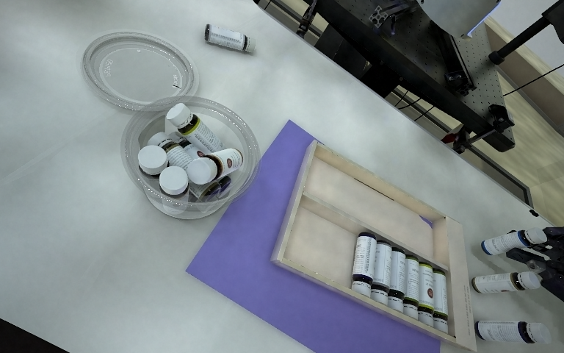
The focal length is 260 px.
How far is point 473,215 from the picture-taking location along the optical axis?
1.615ft

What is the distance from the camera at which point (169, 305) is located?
0.776 ft

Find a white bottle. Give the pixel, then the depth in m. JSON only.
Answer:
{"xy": [510, 238], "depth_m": 0.383}

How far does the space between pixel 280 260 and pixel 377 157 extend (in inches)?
11.01

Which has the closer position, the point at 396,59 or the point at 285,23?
the point at 396,59

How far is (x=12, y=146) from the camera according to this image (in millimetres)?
241

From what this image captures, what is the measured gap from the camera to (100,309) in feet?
0.709

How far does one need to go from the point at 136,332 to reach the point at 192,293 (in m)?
0.051

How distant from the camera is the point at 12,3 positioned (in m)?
0.303

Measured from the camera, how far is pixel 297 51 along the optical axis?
0.495m

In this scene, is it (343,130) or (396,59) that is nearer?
(343,130)

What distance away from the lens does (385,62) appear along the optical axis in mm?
575

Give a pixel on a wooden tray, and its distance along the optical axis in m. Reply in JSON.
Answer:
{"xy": [317, 215], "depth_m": 0.343}

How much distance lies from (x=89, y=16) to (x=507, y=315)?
29.62 inches

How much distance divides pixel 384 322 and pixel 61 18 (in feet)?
1.799

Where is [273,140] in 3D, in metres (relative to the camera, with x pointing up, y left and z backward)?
(0.052, 0.012, -0.373)

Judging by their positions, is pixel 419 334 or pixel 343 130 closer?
pixel 419 334

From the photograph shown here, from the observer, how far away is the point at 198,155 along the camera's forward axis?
0.866 feet

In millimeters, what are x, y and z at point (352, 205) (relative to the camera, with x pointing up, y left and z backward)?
(-42, -102, -376)

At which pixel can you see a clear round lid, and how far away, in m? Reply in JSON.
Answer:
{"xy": [153, 73], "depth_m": 0.337}
